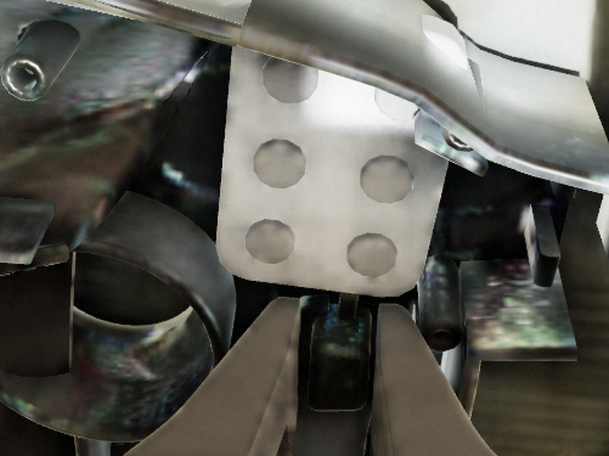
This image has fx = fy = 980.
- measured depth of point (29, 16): 9.1 cm
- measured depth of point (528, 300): 10.7 cm
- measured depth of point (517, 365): 13.1 cm
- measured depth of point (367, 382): 11.6 cm
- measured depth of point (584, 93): 10.1 cm
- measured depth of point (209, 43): 10.2 cm
